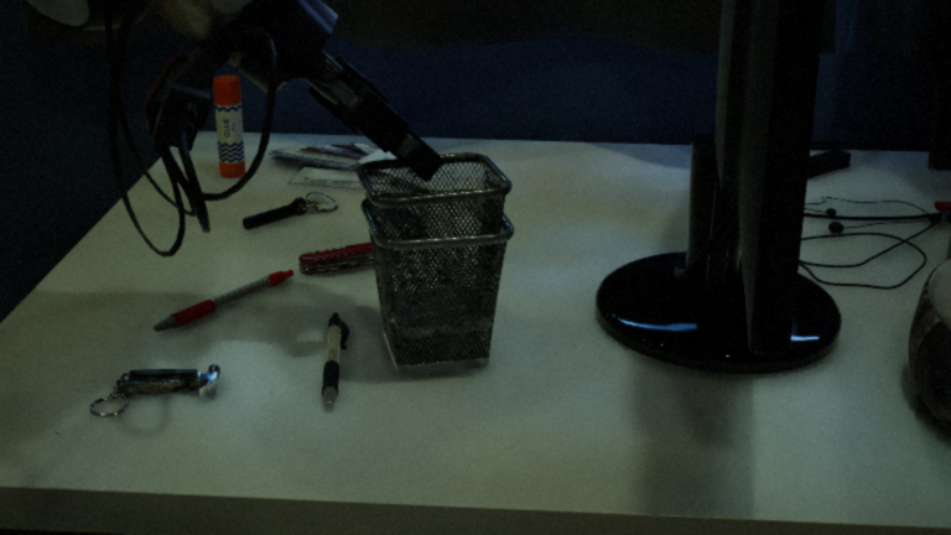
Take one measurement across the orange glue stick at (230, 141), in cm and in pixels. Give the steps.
True span: about 7.7 cm
Edges: (228, 105), (233, 178)
Span in the image = sqrt((233 - 228)^2 + (178 - 105)^2) = 73 px
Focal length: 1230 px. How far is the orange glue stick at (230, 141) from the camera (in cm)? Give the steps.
Distance from the camera = focal length * true span / span in the image = 1230 * 7.7 / 73 = 129.7 cm
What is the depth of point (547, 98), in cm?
141.3
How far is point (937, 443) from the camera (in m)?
0.809
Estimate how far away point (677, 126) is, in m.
1.419
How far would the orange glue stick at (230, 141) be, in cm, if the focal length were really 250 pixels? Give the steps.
Distance from the camera = focal length * true span / span in the image = 250 * 7.7 / 73 = 26.4 cm
